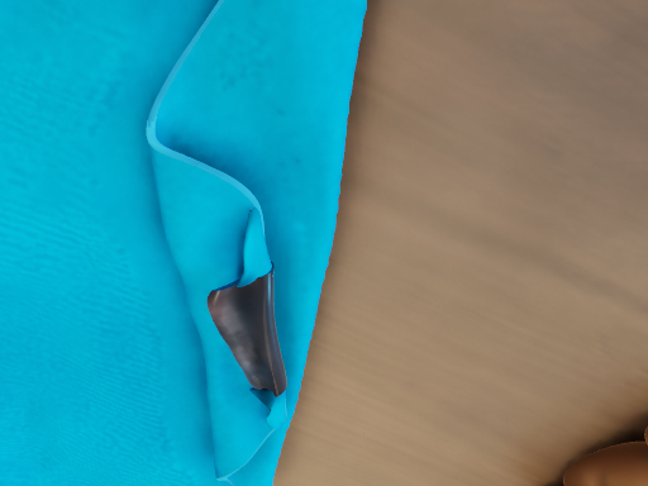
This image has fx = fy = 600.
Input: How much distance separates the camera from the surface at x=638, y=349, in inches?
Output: 7.7 in
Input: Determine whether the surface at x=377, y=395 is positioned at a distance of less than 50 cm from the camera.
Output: Yes
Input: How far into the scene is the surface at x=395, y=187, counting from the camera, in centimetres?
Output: 15.4 cm
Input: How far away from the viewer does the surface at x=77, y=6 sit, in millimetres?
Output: 111 mm
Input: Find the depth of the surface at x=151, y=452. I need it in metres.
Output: 0.213 m
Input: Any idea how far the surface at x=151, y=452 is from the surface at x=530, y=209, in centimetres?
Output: 14.5 cm
